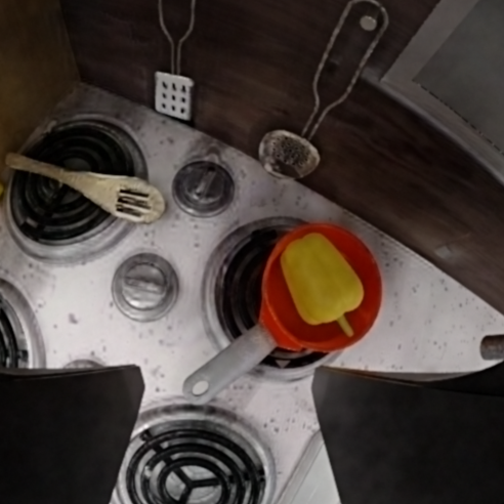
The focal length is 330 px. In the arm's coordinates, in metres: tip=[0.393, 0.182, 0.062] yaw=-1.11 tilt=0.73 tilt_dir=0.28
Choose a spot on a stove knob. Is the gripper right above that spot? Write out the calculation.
Stove knob: pixel (140, 286)
Going straight down, the gripper lands at: (202, 355)
Error right in the image ~ -0.045 m
Error up in the image ~ 0.048 m
Image right, in the arm's axes = (cos(yaw), sin(yaw)) = (cos(-1.11), sin(-1.11)) = (0.445, -0.896)
Image up, in the arm's axes = (-sin(yaw), cos(yaw)) = (0.896, 0.445)
Move = error right * image right + error up * image up = -0.045 * (0.445, -0.896) + 0.048 * (0.896, 0.445) = (0.023, 0.062) m
Goal = tip + move = (0.393, 0.182) + (0.023, 0.062) = (0.416, 0.244) m
Length of the move = sqrt(0.023**2 + 0.062**2) = 0.066 m
Lined up (within 0.02 m)? 0.066 >= 0.02, so no
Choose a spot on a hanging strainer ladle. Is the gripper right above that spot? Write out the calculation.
Hanging strainer ladle: pixel (291, 170)
Going straight down, the gripper lands at: (202, 355)
Error right in the image ~ 0.066 m
Error up in the image ~ 0.144 m
Image right, in the arm's axes = (cos(yaw), sin(yaw)) = (cos(-1.11), sin(-1.11)) = (0.445, -0.896)
Image up, in the arm's axes = (-sin(yaw), cos(yaw)) = (0.896, 0.445)
Move = error right * image right + error up * image up = 0.066 * (0.445, -0.896) + 0.144 * (0.896, 0.445) = (0.158, 0.005) m
Goal = tip + move = (0.393, 0.182) + (0.158, 0.005) = (0.551, 0.187) m
Length of the move = sqrt(0.158**2 + 0.005**2) = 0.158 m
Lined up (within 0.02 m)? 0.158 >= 0.02, so no
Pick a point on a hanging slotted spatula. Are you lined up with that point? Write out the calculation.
Hanging slotted spatula: pixel (159, 97)
Going straight down, the gripper lands at: (202, 355)
Error right in the image ~ -0.046 m
Error up in the image ~ 0.198 m
Image right, in the arm's axes = (cos(yaw), sin(yaw)) = (cos(-1.11), sin(-1.11)) = (0.445, -0.896)
Image up, in the arm's axes = (-sin(yaw), cos(yaw)) = (0.896, 0.445)
Move = error right * image right + error up * image up = -0.046 * (0.445, -0.896) + 0.198 * (0.896, 0.445) = (0.157, 0.129) m
Goal = tip + move = (0.393, 0.182) + (0.157, 0.129) = (0.550, 0.311) m
Length of the move = sqrt(0.157**2 + 0.129**2) = 0.203 m
Lined up (within 0.02 m)? 0.203 >= 0.02, so no
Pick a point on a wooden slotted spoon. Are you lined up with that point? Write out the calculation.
Wooden slotted spoon: pixel (85, 183)
Going straight down, the gripper lands at: (202, 355)
Error right in the image ~ -0.097 m
Error up in the image ~ 0.125 m
Image right, in the arm's axes = (cos(yaw), sin(yaw)) = (cos(-1.11), sin(-1.11)) = (0.445, -0.896)
Image up, in the arm's axes = (-sin(yaw), cos(yaw)) = (0.896, 0.445)
Move = error right * image right + error up * image up = -0.097 * (0.445, -0.896) + 0.125 * (0.896, 0.445) = (0.069, 0.143) m
Goal = tip + move = (0.393, 0.182) + (0.069, 0.143) = (0.462, 0.325) m
Length of the move = sqrt(0.069**2 + 0.143**2) = 0.159 m
Lined up (within 0.02 m)? 0.159 >= 0.02, so no
